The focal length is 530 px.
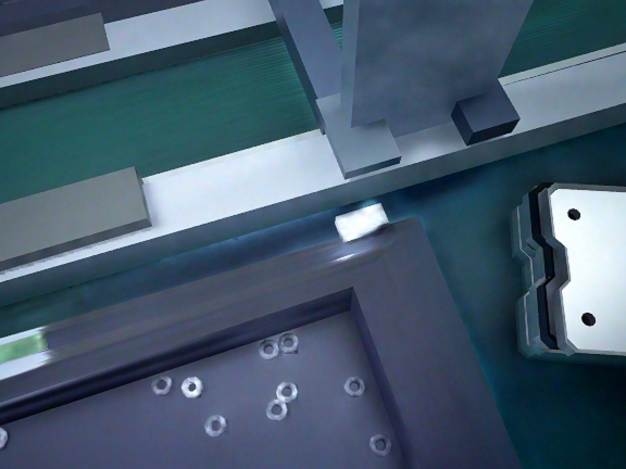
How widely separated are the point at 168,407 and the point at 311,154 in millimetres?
93

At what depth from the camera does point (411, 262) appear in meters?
0.170

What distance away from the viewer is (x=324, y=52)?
0.183 metres

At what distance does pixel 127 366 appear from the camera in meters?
0.159

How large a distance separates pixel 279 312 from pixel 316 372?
2.2 centimetres

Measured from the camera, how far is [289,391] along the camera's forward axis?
16.3 centimetres

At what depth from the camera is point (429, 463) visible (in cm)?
14.8

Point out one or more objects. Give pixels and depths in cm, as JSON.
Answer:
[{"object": "notched rectangular plate", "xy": [554, 273], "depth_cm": 15.8}]

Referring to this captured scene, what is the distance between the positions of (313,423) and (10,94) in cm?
16.0

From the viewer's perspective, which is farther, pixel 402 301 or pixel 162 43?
pixel 162 43

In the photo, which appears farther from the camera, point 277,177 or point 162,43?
point 162,43

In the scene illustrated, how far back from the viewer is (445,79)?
0.161 meters

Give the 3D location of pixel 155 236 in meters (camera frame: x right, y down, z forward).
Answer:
(-0.050, 0.000, 0.169)

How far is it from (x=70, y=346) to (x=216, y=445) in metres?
0.053

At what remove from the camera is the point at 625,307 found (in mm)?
150

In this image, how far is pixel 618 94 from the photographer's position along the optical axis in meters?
0.192

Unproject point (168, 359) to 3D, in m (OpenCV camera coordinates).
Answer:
(-0.044, 0.038, 0.163)

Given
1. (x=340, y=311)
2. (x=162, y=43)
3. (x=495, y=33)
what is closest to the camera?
(x=495, y=33)
